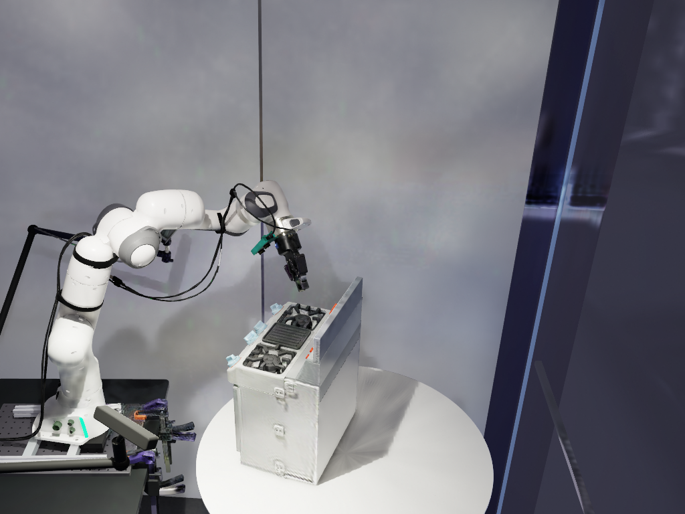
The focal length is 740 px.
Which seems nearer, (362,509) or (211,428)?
(362,509)

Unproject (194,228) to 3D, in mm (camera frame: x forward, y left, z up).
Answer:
(2135, 427, 82)

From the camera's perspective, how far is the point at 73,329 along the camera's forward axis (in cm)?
199.3

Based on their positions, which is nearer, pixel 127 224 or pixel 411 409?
pixel 127 224

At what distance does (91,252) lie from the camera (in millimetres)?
1921

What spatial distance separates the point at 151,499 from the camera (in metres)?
2.214

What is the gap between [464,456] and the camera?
90.20 inches

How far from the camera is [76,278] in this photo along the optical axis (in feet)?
6.372

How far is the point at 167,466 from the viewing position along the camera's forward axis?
242.0 centimetres

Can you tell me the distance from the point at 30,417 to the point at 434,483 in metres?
1.263

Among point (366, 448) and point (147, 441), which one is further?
point (366, 448)

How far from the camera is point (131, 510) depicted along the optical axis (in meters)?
2.013

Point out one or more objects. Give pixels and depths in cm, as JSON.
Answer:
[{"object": "grey stove", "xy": [277, 383], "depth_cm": 202.4}]

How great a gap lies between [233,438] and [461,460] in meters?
0.717

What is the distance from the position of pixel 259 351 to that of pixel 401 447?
564 millimetres

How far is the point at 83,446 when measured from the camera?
2.158 metres

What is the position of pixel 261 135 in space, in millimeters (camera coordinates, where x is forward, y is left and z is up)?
(2597, 286, 428)

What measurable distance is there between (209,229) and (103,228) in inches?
13.26
